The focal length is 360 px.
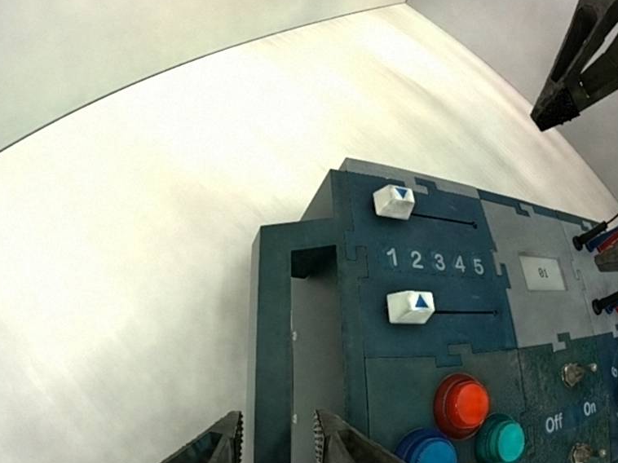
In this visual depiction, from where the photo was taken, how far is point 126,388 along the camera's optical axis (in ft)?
0.60

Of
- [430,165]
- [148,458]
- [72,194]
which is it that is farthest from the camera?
[430,165]

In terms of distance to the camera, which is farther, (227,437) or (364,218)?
(364,218)

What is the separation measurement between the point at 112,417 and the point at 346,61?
0.44m

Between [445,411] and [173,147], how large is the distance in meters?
0.26

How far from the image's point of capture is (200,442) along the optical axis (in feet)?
0.31

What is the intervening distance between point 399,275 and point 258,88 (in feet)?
0.83

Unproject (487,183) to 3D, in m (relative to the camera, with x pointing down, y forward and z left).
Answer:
(-0.053, 0.391, -0.212)

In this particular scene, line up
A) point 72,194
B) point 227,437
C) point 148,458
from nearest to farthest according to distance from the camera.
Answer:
point 227,437
point 148,458
point 72,194

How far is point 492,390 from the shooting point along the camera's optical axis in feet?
0.52

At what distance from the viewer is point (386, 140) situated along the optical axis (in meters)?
0.36

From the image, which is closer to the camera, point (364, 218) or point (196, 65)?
point (364, 218)

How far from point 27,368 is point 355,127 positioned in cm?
34.9

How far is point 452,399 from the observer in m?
0.14

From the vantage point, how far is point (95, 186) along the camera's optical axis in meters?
0.24

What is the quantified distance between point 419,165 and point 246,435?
1.015 ft

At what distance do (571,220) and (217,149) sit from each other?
315 mm

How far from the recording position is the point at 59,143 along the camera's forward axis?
24.1 cm

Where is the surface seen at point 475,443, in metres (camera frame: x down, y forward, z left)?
(0.102, 0.142, -0.081)

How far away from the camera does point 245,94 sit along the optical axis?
1.092 feet

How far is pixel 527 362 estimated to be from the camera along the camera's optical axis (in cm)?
17.6

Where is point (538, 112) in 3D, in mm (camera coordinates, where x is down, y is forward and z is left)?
(-52, 137, -106)
